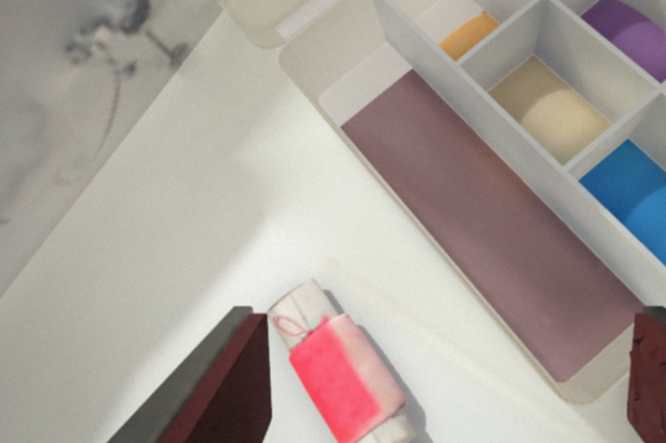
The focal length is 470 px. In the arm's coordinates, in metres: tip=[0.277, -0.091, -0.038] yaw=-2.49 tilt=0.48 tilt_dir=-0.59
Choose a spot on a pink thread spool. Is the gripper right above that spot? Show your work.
Pink thread spool: at (340, 386)
Where the gripper would land: (459, 350)
Error right in the image ~ -0.031 m
Error up in the image ~ -0.009 m
Image right, in the arm's axes = (cos(yaw), sin(yaw)) = (cos(-2.49), sin(-2.49)) = (-0.795, -0.606)
Image up, in the arm's axes = (-sin(yaw), cos(yaw)) = (0.606, -0.795)
Move = error right * image right + error up * image up = -0.031 * (-0.795, -0.606) + (-0.009) * (0.606, -0.795) = (0.019, 0.026) m
Target = tip + move = (0.277, -0.091) + (0.019, 0.026) = (0.296, -0.065) m
Length of the move = sqrt(0.019**2 + 0.026**2) = 0.032 m
Lined up (within 0.02 m)? 0.032 >= 0.02, so no
